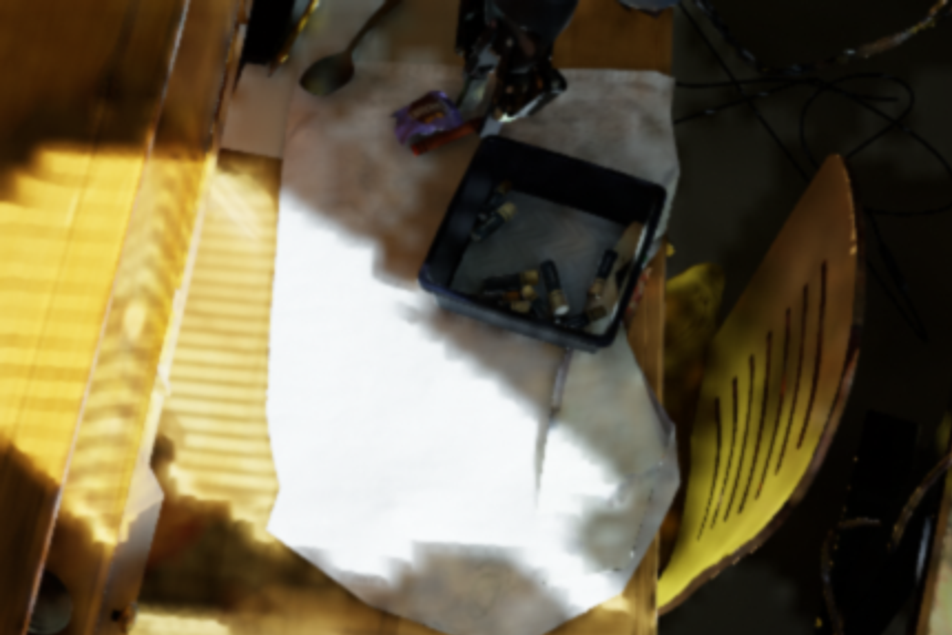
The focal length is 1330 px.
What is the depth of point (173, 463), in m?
1.069
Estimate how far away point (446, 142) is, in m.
1.225
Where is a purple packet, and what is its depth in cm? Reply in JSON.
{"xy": [426, 111], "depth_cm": 122.4}
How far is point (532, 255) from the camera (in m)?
1.174
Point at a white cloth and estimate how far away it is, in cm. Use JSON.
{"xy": [373, 448], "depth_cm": 108.0}
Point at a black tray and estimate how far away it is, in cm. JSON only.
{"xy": [565, 193], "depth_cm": 119.3}
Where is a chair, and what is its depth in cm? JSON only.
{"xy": [787, 439], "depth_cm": 116.4}
